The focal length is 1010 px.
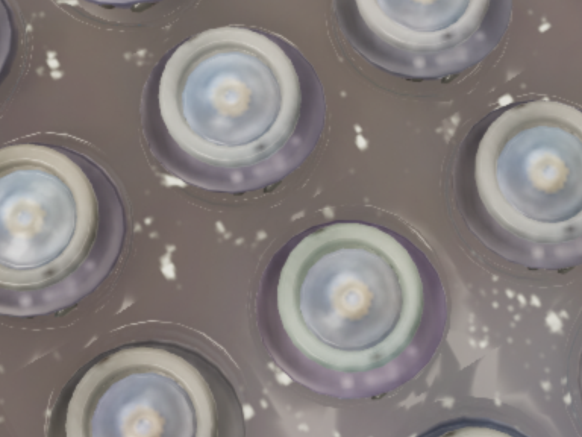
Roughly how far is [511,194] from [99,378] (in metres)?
0.09

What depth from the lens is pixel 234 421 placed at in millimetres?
204

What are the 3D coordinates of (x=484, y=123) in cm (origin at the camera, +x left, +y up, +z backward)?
(-4.1, 2.0, -21.4)

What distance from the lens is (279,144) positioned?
0.690 feet

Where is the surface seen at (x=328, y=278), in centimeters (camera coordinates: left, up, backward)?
(-0.8, -1.2, -20.6)

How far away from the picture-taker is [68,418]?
201 millimetres

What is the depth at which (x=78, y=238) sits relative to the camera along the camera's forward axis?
8.13 inches

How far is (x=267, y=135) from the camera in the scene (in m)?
0.21

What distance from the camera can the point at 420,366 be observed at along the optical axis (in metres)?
0.20

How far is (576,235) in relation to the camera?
207mm

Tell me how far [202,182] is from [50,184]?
31 millimetres

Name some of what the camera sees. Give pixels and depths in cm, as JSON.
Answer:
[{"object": "round stepped component", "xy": [0, 258], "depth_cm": 20.8}]

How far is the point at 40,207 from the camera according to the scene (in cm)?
20.8
